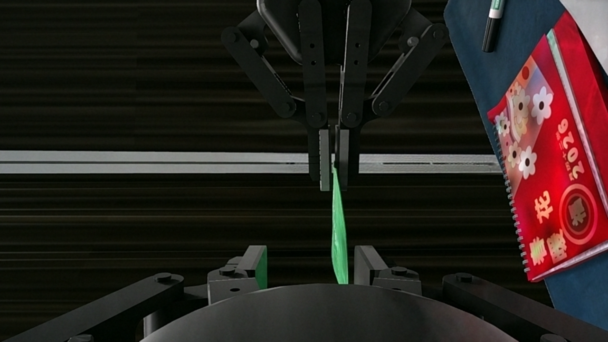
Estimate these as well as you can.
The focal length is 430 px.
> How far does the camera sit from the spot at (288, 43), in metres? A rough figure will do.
about 0.24 metres
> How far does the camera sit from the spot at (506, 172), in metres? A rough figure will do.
about 0.50 metres
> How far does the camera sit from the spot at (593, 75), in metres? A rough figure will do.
about 0.36 metres
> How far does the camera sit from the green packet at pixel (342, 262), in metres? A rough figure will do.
about 0.20 metres
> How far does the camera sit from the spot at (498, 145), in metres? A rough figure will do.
about 0.52 metres
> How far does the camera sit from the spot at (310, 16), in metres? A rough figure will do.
about 0.23 metres
